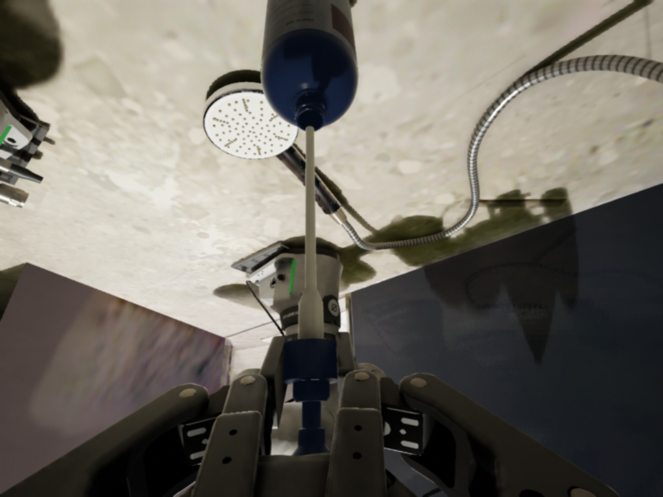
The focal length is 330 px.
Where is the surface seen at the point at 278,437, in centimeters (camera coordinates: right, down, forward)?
(-8.0, 28.3, 50.0)

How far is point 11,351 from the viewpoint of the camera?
2.242ft

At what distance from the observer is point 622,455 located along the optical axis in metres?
0.50

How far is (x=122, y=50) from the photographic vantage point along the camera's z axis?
342 millimetres

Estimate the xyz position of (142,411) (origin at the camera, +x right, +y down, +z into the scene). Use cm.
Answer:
(-5.6, 4.9, 9.9)

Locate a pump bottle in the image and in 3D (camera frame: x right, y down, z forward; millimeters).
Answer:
[322,92], at (-6, -105, 226)

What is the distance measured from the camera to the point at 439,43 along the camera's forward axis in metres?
0.35

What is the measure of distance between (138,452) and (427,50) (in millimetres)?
403

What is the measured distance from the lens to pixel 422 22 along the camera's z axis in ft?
1.08

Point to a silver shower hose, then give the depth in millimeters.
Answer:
(612, 62), 311 millimeters

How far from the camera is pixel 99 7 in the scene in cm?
30.6

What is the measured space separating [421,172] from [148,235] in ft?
1.73

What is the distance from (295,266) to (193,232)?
0.21m

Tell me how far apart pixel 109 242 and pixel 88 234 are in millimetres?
41

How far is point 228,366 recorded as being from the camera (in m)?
1.48

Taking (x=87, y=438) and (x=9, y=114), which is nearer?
(x=9, y=114)

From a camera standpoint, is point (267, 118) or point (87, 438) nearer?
point (267, 118)

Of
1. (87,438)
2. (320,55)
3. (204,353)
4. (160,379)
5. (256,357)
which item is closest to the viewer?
(320,55)

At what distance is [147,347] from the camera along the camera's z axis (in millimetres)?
1011
